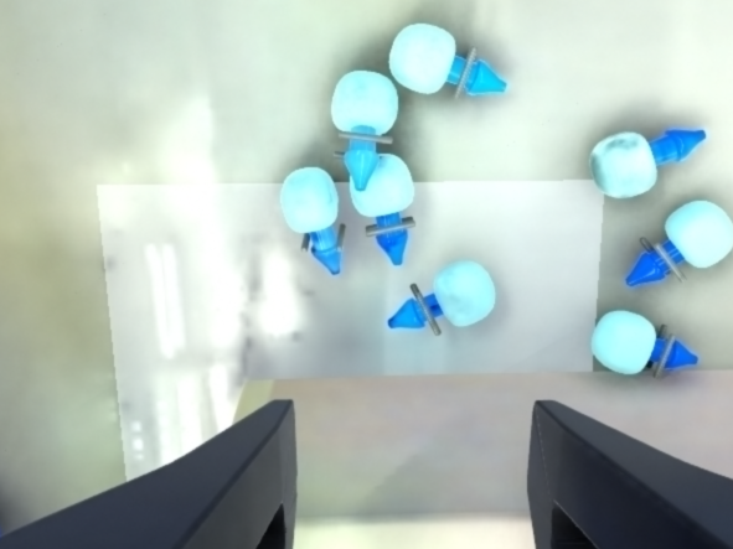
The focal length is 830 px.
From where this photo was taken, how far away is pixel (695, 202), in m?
approximately 0.169m
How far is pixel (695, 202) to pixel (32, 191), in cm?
approximately 13.7cm
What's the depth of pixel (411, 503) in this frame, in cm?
approximately 13.3cm
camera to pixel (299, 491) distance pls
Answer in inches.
approximately 5.4in
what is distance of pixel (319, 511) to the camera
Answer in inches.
approximately 5.2in
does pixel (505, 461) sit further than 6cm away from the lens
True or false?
true
